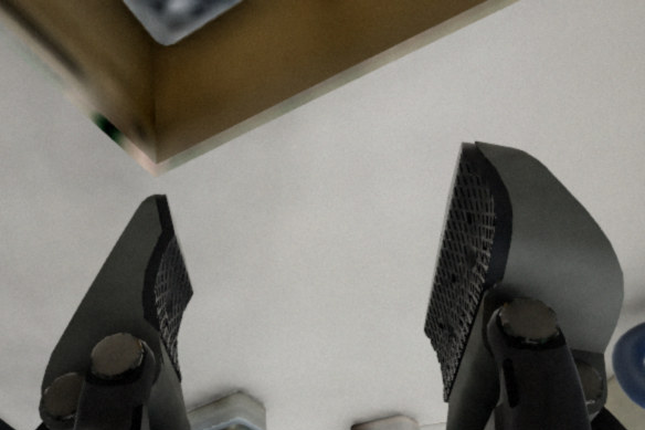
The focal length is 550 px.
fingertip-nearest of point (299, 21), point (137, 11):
Point (299, 21)
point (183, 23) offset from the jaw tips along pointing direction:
7.0 centimetres
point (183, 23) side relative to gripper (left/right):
Left
